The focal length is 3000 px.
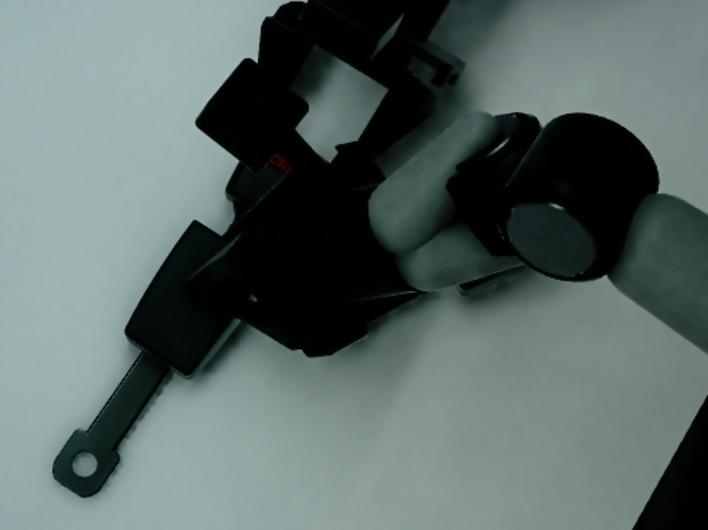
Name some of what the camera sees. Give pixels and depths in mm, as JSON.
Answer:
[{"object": "black buckle receiver", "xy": [162, 306], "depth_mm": 1594}]

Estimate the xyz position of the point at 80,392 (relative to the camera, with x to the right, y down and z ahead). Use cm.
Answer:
(-14.7, 6.8, 160.9)

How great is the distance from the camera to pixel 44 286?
162.4 cm

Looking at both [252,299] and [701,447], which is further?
[701,447]

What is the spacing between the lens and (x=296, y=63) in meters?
1.642

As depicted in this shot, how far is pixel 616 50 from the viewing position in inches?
65.94

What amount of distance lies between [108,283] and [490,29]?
0.257 m

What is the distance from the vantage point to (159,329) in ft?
5.227

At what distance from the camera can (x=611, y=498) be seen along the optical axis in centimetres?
160.5

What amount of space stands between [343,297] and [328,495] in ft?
0.440

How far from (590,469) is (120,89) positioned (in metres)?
0.333

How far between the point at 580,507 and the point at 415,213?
0.736 feet

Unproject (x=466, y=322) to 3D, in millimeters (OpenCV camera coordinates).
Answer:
(61, 31, 1628)

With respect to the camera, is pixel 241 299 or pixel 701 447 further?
pixel 701 447

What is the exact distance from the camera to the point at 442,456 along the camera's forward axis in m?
1.607

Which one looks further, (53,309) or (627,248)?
(53,309)

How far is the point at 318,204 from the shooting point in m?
1.517

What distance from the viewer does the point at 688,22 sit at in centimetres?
168.1
